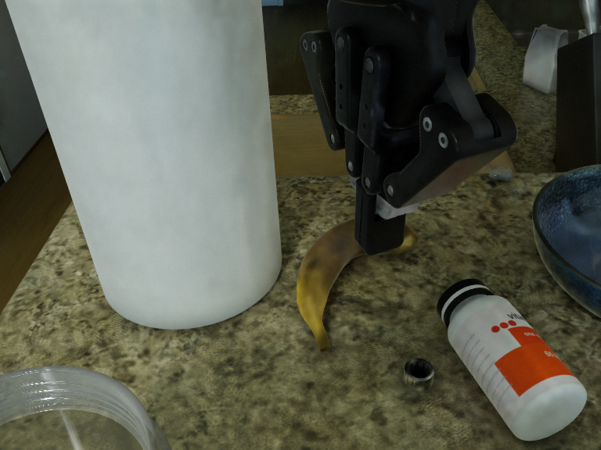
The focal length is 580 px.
- camera-nearest of the small hollow cylinder near (420, 371) and the overripe banana near (340, 237): The small hollow cylinder.
- depth reading for the white paper towel roll near (117, 131): 34.5 cm.
- the surface at (308, 347) camera distance: 43.0 cm.
- distance from camera to the surface at (332, 319): 45.1 cm.
- true distance the white paper towel roll near (117, 131) to the white container near (503, 341): 26.8 cm.
- the white container near (503, 341) depth value: 36.3 cm.
- the surface at (60, 80) camera depth: 33.5 cm.
